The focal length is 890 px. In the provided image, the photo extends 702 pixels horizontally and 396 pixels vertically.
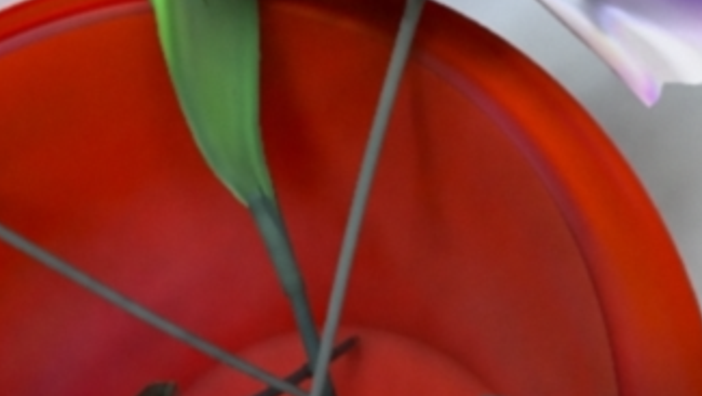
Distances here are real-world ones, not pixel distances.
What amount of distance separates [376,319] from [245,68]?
13.5 centimetres

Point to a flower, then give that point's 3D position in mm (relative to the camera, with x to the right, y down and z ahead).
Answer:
(210,72), at (-29, -26, 182)

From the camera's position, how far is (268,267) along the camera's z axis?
0.274 metres

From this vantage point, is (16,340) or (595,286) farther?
(16,340)

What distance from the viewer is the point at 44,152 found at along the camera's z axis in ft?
0.703

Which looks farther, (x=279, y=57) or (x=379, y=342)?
(x=379, y=342)

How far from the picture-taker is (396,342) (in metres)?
0.303

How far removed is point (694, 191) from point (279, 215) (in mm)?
177

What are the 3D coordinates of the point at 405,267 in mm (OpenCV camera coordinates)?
(15, 19, 252)

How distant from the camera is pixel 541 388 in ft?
0.714

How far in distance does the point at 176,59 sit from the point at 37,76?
0.039 metres

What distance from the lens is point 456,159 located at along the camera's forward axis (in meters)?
0.181

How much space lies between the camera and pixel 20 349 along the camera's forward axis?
0.802ft

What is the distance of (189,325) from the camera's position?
0.943 feet

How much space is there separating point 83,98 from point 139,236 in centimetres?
5.4

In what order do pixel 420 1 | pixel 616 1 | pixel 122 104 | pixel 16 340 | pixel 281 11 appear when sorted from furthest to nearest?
pixel 16 340 → pixel 122 104 → pixel 281 11 → pixel 420 1 → pixel 616 1

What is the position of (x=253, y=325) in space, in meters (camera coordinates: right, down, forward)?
(-0.033, 0.043, 0.302)

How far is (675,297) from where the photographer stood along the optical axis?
13.1 cm
